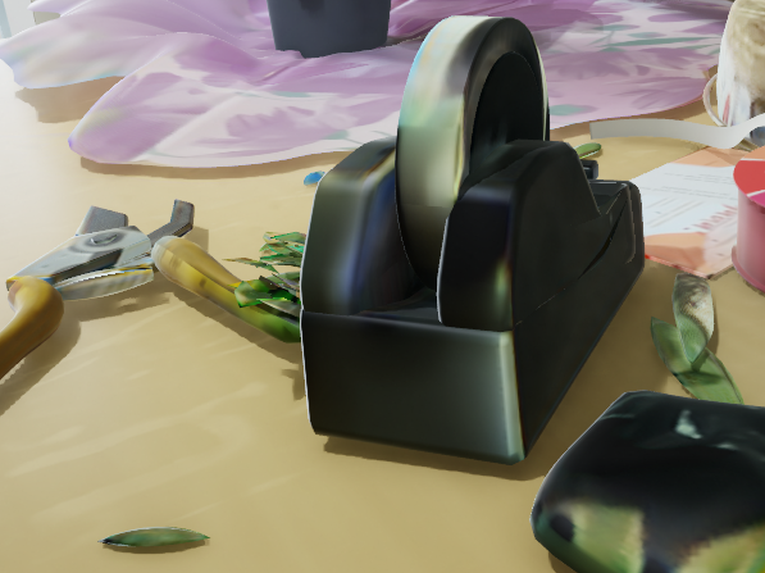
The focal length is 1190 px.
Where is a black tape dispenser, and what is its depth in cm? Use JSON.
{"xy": [377, 346], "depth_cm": 39.1}
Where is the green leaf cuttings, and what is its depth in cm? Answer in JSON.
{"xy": [268, 294], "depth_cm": 45.1}
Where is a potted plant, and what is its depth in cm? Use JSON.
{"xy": [322, 12], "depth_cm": 95.8}
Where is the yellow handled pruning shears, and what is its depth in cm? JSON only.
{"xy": [35, 300], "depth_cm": 50.2}
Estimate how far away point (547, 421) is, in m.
0.411
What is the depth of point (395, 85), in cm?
85.0
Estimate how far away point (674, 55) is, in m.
0.867
